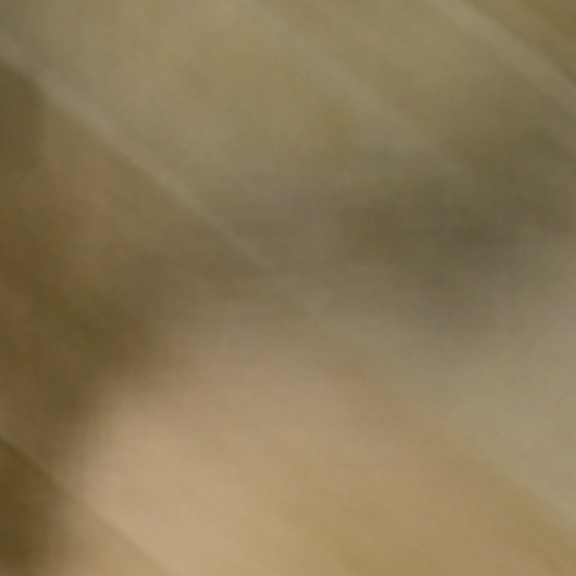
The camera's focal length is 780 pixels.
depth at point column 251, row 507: 21 centimetres
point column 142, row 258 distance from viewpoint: 22 centimetres
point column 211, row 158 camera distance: 22 centimetres
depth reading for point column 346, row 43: 22 centimetres
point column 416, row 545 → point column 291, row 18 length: 15 centimetres
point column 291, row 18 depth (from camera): 22 centimetres
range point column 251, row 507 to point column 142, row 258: 7 centimetres
